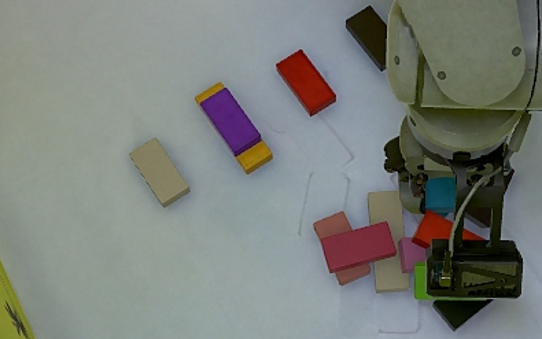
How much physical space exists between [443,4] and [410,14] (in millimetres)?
19

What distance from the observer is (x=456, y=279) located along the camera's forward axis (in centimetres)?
66.1

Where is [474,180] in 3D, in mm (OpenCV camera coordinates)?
(157, 8, 717)

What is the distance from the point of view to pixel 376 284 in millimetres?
791

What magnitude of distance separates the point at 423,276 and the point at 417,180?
0.09 metres

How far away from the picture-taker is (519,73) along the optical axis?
52.2 centimetres

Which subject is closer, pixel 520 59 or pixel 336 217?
pixel 520 59

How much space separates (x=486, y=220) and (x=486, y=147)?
20.1 cm

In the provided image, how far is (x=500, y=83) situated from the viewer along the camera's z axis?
523 mm

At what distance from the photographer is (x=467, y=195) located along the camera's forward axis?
2.125ft

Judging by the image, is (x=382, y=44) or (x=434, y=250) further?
(x=382, y=44)

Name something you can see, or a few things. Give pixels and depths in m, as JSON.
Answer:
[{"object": "red block", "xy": [308, 77], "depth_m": 0.871}, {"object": "beige block", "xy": [161, 172], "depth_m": 0.846}, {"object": "dark brown block", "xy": [372, 29], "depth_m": 0.884}, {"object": "yellow-orange block", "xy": [257, 151], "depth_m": 0.847}, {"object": "purple block", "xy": [216, 104], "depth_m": 0.853}, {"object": "pink block", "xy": [408, 262], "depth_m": 0.782}]

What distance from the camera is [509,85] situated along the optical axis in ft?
1.72

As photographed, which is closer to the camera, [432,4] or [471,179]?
[432,4]

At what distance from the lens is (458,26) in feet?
1.67

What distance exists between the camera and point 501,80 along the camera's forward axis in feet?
1.71

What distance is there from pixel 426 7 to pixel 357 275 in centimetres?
33.9

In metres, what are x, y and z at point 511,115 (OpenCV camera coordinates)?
(0.157, -0.035, 0.609)
